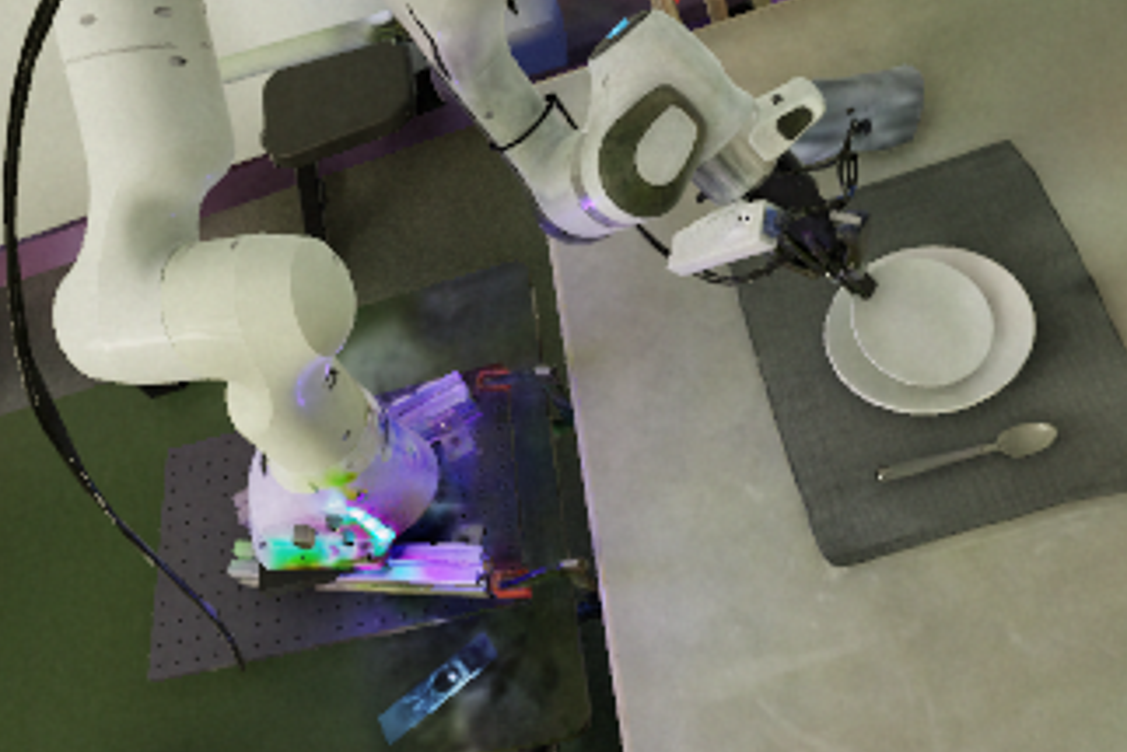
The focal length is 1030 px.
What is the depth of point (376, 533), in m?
1.066
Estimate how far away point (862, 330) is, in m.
1.017
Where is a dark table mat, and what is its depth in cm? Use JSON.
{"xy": [1051, 386], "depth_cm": 99.0}
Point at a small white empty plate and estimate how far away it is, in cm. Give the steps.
Pixel: (939, 309)
Opposite edges: (851, 321), (993, 321)
Apparent size = 993 − 851 = 142 px
True size ≈ 14.1 cm
Depth = focal length × true size / apparent size = 1030 × 14.1 / 142 = 102.3 cm
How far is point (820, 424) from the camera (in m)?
1.045
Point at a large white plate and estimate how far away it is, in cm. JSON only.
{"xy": [1020, 309], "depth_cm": 101.2}
